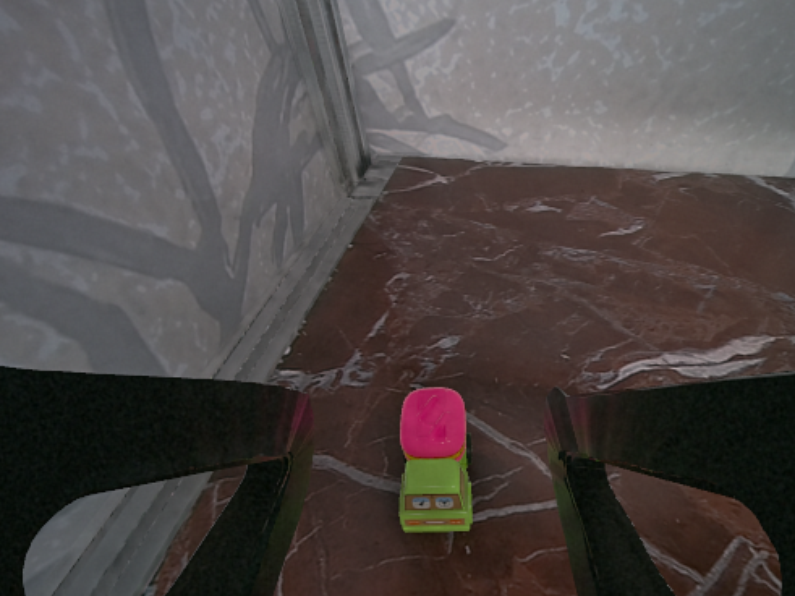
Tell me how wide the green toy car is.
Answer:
Approximately 0.029 m.
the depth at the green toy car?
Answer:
Its depth is about 0.150 m.
